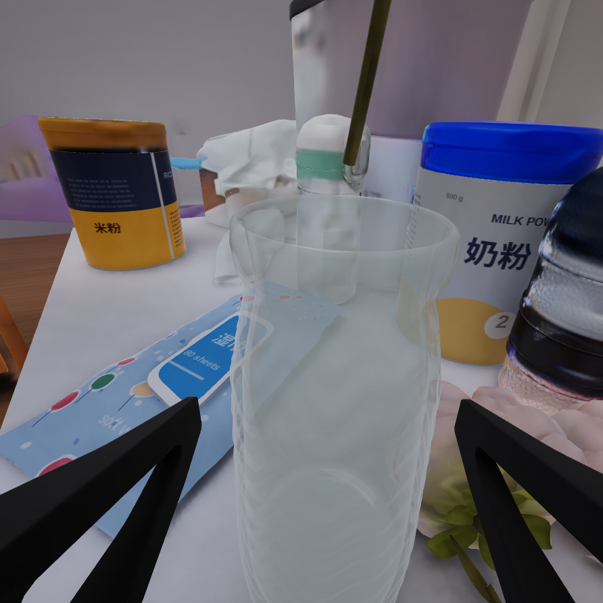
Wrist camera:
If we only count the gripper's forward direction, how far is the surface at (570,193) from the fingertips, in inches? ~4.2 inches
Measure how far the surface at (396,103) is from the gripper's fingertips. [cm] ~29.7 centimetres
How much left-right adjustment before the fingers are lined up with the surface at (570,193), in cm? Right: 14.2 centimetres
